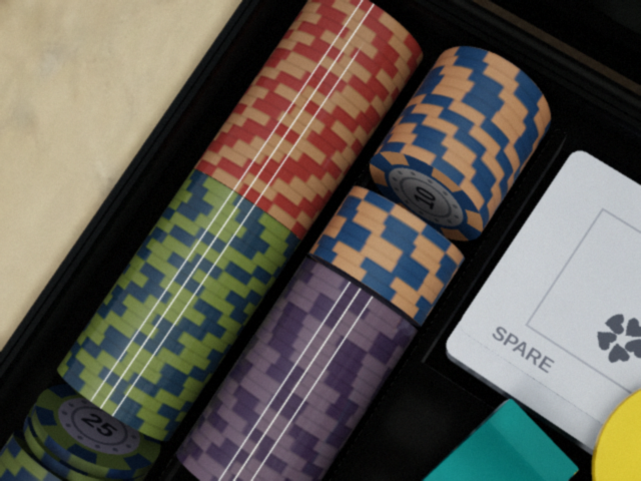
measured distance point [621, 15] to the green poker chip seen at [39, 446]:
20.3 centimeters
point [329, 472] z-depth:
30.9 centimeters
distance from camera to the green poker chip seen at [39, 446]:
28.3 centimeters
